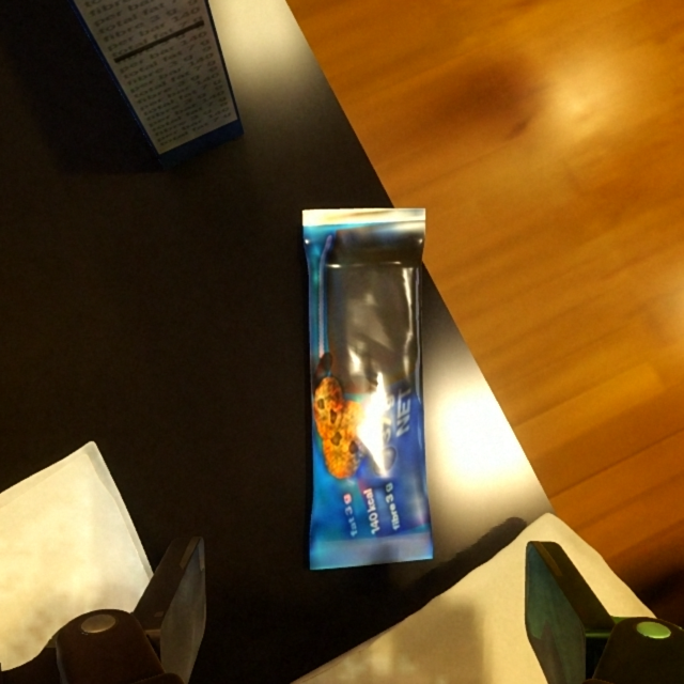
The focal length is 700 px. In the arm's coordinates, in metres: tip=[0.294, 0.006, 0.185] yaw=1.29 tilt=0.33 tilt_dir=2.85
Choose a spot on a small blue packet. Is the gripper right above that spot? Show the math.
Small blue packet: at (375, 499)
Where the gripper would land: (354, 536)
Offset right in the image ≈ 0.008 m
Offset up in the image ≈ 0.013 m
Image right, in the arm's axes = (cos(yaw), sin(yaw)) = (cos(1.29), sin(1.29)) = (0.277, 0.961)
Image up, in the arm's axes = (-sin(yaw), cos(yaw)) = (-0.961, 0.277)
Move = offset right × image right + offset up × image up = 0.008 × (0.277, 0.961) + 0.013 × (-0.961, 0.277) = (-0.010, 0.011) m
New position = tip + move = (0.294, 0.006) + (-0.010, 0.011) = (0.284, 0.017) m
Distance to move = √((-0.010)² + 0.011²) = 0.015 m
Lined up (within 0.02 m)? 0.015 < 0.02, so yes
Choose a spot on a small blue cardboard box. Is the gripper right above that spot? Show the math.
Small blue cardboard box: at (193, 110)
Where the gripper would land: (354, 536)
Offset right in the image ≈ -0.061 m
Offset up in the image ≈ 0.157 m
Image right, in the arm's axes = (cos(yaw), sin(yaw)) = (cos(1.29), sin(1.29)) = (0.277, 0.961)
Image up, in the arm's axes = (-sin(yaw), cos(yaw)) = (-0.961, 0.277)
Move = offset right × image right + offset up × image up = -0.061 × (0.277, 0.961) + 0.157 × (-0.961, 0.277) = (-0.168, -0.015) m
New position = tip + move = (0.294, 0.006) + (-0.168, -0.015) = (0.126, -0.009) m
Distance to move = √((-0.168)² + (-0.015)²) = 0.169 m
Lined up (within 0.02 m)? 0.169 ≥ 0.02, so no
